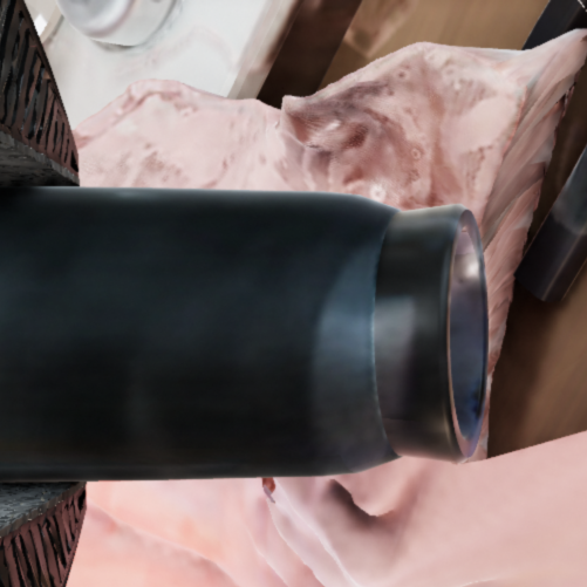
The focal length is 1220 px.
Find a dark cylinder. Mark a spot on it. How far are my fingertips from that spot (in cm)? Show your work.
Where the fingertips would meet: pixel (63, 332), depth ≈ 20.1 cm
Dark cylinder: pixel (361, 318), depth ≈ 15.9 cm
Ahead = object depth - fingertip depth = 15.9 - 20.1 = -4.2 cm
Right of the fingertips ≈ 5.3 cm
Down from the fingertips ≈ -0.2 cm
Straight-line distance = √(ahead² + right² + down²) = √((-4.2)² + 5.3² + (-0.2)²) = 6.8 cm
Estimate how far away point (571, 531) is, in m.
0.35
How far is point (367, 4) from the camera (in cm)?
47.8
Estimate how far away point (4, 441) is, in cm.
17.0
